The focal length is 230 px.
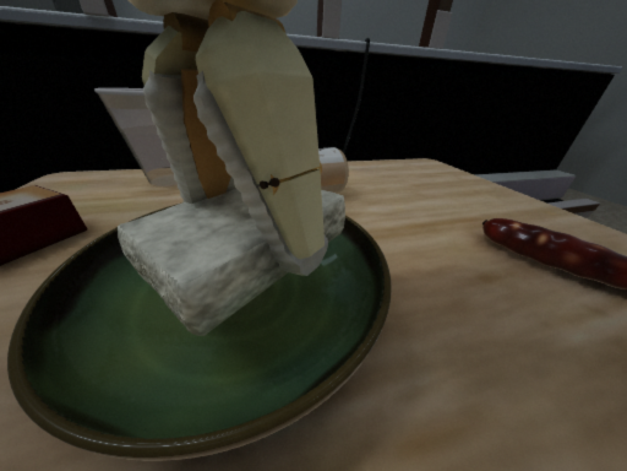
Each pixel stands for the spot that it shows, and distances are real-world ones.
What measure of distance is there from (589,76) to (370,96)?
116.8 cm

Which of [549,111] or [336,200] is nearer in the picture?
[336,200]

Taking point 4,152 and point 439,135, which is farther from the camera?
point 439,135

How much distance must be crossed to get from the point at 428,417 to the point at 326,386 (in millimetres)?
75

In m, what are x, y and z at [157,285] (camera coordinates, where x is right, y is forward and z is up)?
(-0.063, 0.092, -0.020)

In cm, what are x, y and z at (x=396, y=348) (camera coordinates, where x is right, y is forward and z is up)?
(5.4, 15.0, -7.5)

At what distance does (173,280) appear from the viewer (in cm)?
8.1

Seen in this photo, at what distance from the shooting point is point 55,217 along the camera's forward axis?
0.741 ft

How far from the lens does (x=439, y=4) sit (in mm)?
806

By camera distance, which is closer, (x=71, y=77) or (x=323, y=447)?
(x=323, y=447)

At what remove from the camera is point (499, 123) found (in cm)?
112.8

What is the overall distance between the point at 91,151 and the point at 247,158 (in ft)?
3.409

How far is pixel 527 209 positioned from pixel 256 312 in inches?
16.42

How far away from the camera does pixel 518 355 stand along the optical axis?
0.150m

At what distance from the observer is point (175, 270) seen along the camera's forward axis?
0.084m

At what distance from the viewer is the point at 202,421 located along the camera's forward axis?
0.299 ft

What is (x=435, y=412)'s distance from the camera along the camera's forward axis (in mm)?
121
